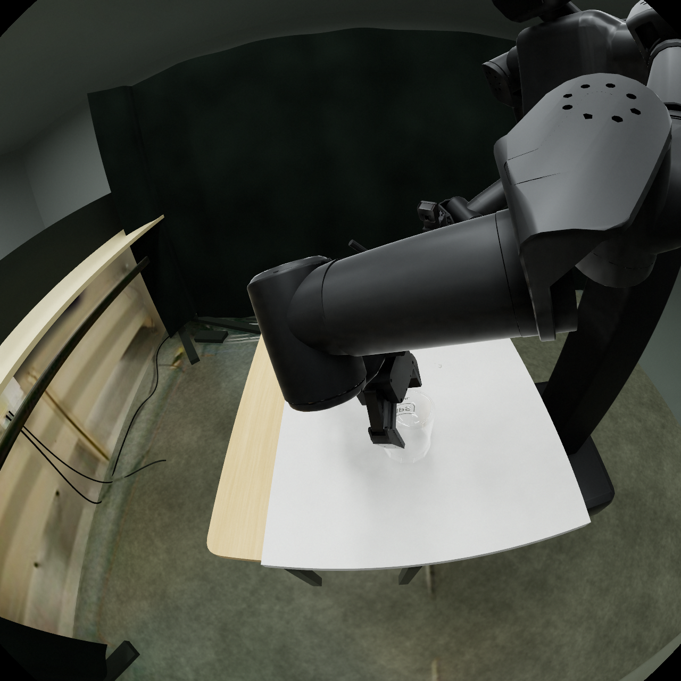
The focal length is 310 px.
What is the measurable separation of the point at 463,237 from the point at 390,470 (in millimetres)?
390

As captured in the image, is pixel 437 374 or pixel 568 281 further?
pixel 437 374

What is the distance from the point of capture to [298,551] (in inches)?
14.17

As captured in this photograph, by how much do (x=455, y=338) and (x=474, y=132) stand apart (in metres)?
1.755

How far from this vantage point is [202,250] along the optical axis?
1.769 meters

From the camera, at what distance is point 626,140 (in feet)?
0.233

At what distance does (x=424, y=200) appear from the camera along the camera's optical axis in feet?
5.469

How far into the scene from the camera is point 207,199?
154.1 centimetres

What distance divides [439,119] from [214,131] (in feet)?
3.945

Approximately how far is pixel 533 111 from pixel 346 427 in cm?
49.8

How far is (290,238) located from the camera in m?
1.752

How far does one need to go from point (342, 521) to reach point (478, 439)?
0.831 ft

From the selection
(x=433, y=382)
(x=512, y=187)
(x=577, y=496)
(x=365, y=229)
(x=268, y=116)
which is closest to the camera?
(x=512, y=187)

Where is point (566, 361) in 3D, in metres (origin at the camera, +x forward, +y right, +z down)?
(0.685, 0.602, 0.056)

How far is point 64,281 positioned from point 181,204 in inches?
33.00

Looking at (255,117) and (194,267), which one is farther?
(194,267)

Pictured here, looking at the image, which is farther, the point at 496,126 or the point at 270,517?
the point at 496,126

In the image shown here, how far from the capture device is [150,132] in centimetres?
127.9

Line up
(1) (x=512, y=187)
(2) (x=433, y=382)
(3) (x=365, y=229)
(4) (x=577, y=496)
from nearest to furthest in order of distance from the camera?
(1) (x=512, y=187) < (4) (x=577, y=496) < (2) (x=433, y=382) < (3) (x=365, y=229)

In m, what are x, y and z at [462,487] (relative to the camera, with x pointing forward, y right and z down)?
(0.408, 0.180, 0.218)

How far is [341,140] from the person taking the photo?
4.744ft

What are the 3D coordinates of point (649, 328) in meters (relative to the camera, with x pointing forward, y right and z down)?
(0.480, 0.720, -0.028)

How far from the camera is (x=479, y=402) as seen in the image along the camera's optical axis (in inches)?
20.69
